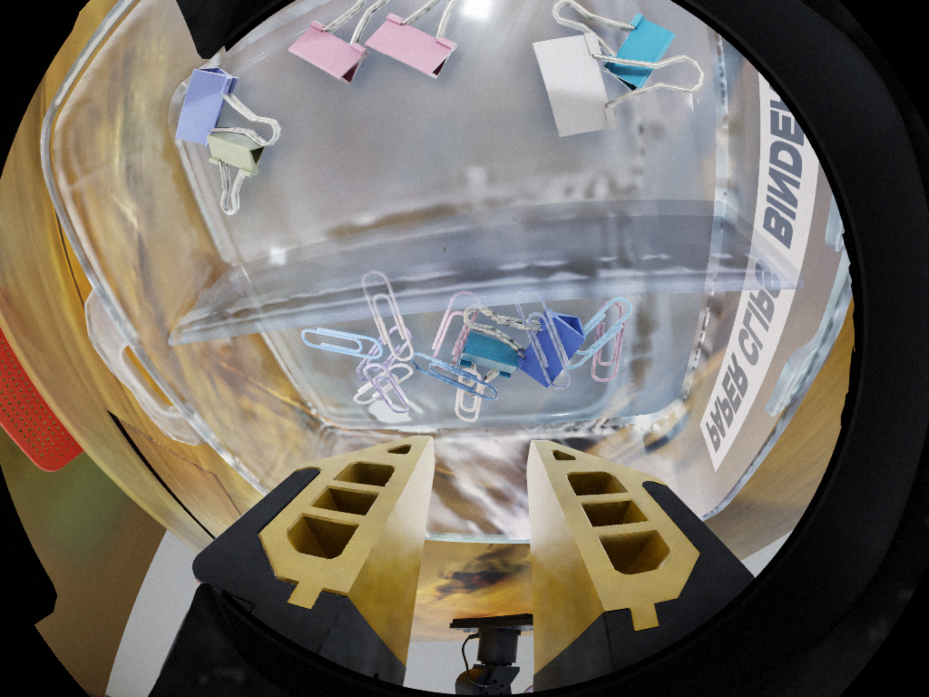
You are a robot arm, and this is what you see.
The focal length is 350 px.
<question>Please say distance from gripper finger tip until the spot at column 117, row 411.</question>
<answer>31.8 cm</answer>
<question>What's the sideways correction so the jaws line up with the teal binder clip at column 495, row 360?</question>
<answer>right 0.3 cm</answer>
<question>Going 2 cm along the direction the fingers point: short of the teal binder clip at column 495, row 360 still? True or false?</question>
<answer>false</answer>
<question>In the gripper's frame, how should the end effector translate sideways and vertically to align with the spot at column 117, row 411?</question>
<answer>left 30.6 cm, down 6.9 cm</answer>
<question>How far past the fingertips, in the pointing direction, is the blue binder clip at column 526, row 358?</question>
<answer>1.1 cm</answer>
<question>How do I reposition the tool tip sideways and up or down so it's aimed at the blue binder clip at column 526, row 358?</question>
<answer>right 1.2 cm, up 2.5 cm</answer>
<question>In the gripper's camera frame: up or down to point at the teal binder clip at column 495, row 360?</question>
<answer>up</answer>
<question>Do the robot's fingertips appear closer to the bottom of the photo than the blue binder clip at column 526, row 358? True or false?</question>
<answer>true</answer>
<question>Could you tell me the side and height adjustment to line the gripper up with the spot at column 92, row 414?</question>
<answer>left 41.4 cm, down 10.0 cm</answer>
